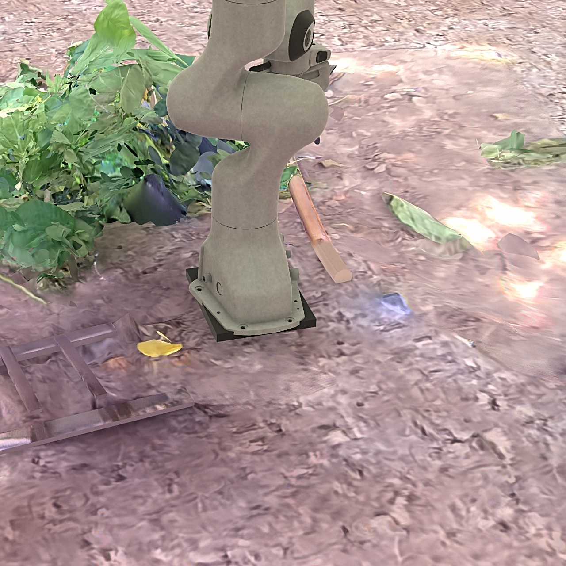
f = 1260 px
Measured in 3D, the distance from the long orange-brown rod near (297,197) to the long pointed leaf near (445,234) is 0.30 metres.
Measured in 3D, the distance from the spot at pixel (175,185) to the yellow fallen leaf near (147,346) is 0.47 metres.
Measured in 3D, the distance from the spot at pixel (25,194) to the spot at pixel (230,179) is 0.61 metres.
